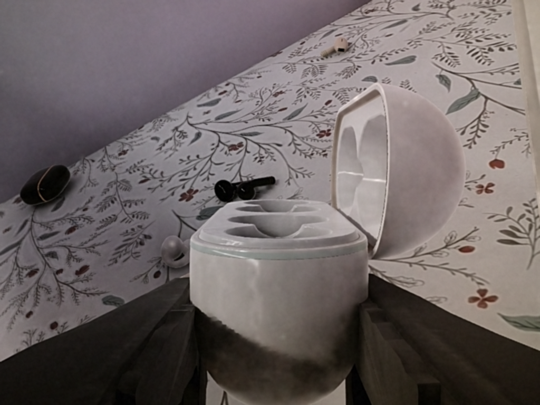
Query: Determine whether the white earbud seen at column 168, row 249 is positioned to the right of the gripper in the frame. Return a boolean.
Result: false
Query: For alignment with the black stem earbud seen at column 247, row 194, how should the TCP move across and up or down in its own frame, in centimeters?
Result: 1.8 to the left, 11.3 down
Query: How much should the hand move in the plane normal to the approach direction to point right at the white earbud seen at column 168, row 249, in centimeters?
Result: 7.2 to the left, 13.5 down
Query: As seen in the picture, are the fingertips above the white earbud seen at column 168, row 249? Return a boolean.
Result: false
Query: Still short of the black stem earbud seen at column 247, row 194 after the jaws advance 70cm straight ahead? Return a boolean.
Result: false
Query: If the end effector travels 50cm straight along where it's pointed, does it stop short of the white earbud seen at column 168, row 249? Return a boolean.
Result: false
